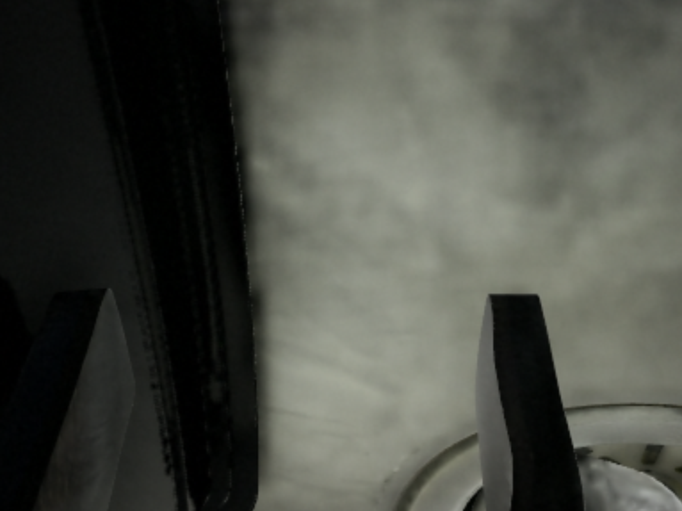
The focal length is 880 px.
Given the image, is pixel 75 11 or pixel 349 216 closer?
pixel 75 11

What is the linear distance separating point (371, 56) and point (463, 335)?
57 millimetres

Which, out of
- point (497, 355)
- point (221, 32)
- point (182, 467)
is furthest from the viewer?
point (182, 467)

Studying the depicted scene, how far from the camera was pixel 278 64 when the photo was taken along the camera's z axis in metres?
0.133

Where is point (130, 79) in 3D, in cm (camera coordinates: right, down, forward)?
(-3.0, -2.5, 12.8)

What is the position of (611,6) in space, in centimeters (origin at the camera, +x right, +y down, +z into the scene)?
(3.6, -3.3, 11.7)

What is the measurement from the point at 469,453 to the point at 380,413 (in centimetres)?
2.1

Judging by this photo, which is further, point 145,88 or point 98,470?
point 145,88

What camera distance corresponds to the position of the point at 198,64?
0.440 feet

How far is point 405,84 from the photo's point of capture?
0.430 ft

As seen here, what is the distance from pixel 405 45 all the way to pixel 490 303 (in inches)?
1.59

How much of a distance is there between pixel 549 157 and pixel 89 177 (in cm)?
6.8

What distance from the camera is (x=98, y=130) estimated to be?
126 millimetres

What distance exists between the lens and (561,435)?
9.5 centimetres

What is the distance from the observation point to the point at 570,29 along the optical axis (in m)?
0.120

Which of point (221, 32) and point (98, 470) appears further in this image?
point (221, 32)

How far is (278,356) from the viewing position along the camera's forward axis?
174 mm

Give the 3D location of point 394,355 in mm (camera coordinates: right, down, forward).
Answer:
(10, 19, 168)

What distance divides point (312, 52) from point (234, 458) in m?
0.101

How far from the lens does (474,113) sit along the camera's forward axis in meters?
0.132

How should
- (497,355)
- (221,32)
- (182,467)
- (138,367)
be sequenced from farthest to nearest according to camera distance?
(182,467) → (138,367) → (221,32) → (497,355)

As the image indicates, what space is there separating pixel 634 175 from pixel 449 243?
0.032 meters

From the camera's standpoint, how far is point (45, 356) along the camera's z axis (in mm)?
107
